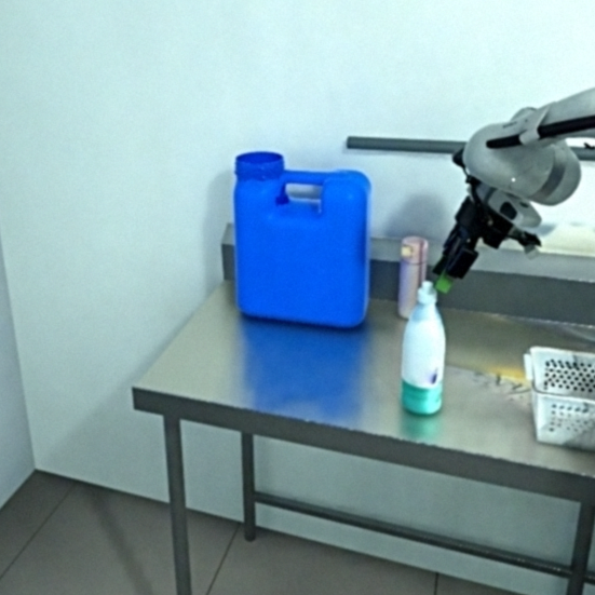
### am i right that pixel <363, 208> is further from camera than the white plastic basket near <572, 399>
yep

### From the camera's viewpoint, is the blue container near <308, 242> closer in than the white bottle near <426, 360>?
nope

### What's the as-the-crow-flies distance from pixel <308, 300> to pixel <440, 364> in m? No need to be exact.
0.4 meters

